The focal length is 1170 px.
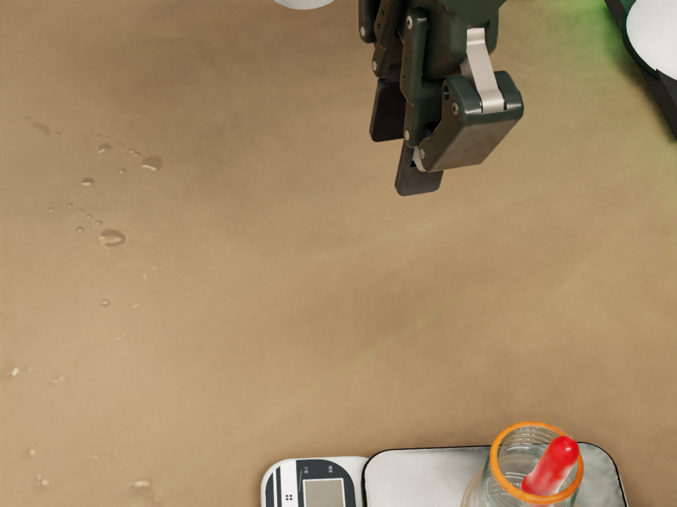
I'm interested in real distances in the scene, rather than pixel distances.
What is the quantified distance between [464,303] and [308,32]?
0.295 m

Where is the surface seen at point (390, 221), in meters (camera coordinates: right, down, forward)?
(0.035, -0.022, 0.798)

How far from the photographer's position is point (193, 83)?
2.906ft

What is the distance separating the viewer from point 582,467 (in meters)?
0.522

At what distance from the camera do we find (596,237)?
796mm

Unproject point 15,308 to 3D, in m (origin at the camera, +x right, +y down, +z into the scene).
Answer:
(-0.204, 0.035, 0.735)

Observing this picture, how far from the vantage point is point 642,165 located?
845 millimetres

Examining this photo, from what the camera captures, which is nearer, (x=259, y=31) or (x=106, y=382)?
(x=106, y=382)

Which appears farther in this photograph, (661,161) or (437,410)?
(661,161)

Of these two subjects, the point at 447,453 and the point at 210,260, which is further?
the point at 210,260

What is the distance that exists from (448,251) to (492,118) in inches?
12.74

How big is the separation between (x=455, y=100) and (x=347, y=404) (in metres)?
0.281

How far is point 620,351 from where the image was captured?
0.731 metres

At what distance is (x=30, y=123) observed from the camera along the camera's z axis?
33.43 inches

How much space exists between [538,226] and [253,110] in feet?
0.751

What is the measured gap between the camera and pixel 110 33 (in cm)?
92.2

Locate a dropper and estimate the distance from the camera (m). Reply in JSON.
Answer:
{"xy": [565, 447], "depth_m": 0.497}

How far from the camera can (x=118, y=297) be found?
0.745 meters
